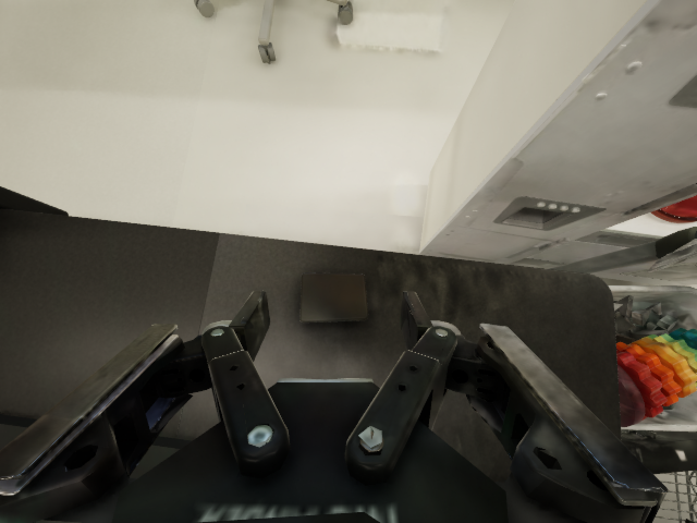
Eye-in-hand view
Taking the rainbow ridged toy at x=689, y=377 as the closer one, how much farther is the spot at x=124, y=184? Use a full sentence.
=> The depth of the spot at x=124, y=184 exceeds that of the rainbow ridged toy at x=689, y=377 by 51.0 cm.
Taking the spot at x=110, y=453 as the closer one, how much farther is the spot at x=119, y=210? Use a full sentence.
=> The depth of the spot at x=119, y=210 exceeds that of the spot at x=110, y=453 by 98.3 cm.
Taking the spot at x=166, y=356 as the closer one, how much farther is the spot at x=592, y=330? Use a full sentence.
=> The depth of the spot at x=592, y=330 exceeds that of the spot at x=166, y=356 by 10.7 cm.
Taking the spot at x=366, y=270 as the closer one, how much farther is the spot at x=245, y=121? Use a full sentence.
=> The depth of the spot at x=245, y=121 exceeds that of the spot at x=366, y=270 by 89.0 cm.
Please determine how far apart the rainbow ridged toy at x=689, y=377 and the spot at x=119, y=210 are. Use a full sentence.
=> The spot at x=119, y=210 lies at a distance from the rainbow ridged toy at x=689, y=377 of about 160.0 cm.
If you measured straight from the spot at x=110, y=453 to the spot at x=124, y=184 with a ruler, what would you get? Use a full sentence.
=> distance from the spot at x=110, y=453 to the spot at x=124, y=184 is roughly 129.8 cm
